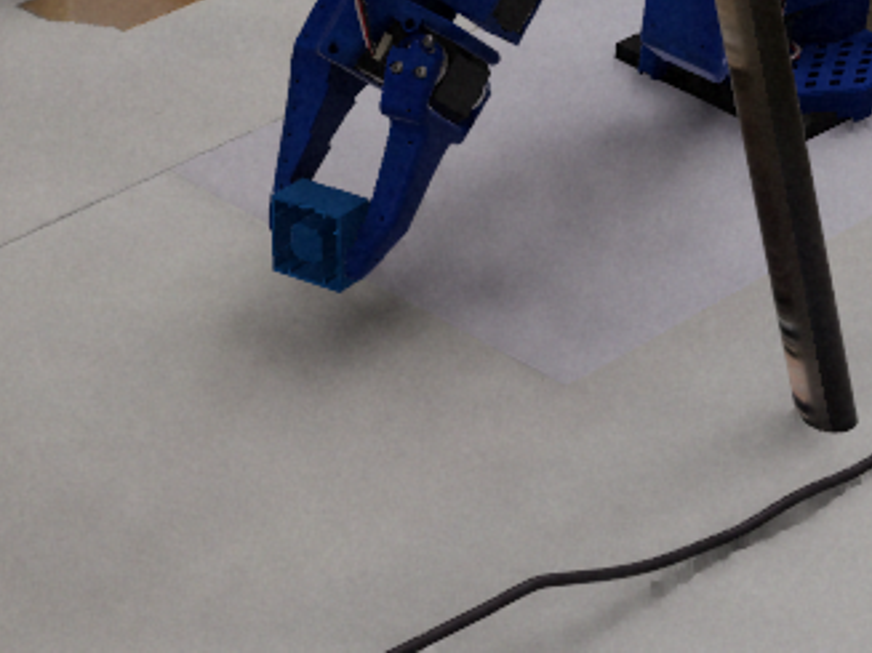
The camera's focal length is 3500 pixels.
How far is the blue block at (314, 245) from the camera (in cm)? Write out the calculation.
Physical size ≈ 3.7 cm
Edges: (309, 282), (323, 184)
Apparent size = sqrt((323 - 309)^2 + (282 - 184)^2) = 99 px
Distance = focal length * physical size / apparent size = 3500 * 3.7 / 99 = 130.8 cm
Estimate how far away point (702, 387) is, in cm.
130.5
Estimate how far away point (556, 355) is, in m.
1.321
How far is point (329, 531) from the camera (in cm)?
122.0
